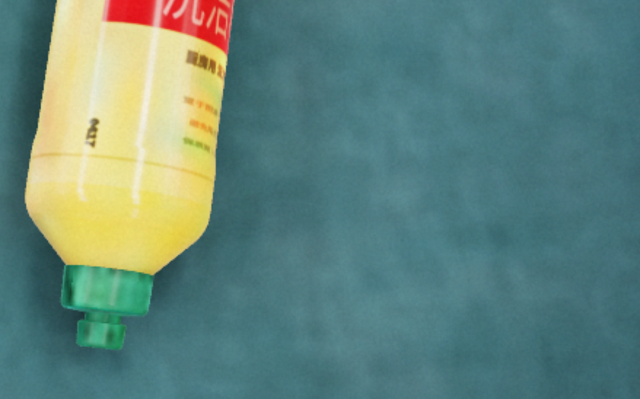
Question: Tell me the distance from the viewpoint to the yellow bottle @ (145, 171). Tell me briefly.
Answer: Somewhere near 0.364 m.

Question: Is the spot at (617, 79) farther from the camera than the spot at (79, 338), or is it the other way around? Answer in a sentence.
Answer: I'd go with the spot at (617, 79).

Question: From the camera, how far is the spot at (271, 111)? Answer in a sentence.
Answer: Its depth is about 0.431 m.

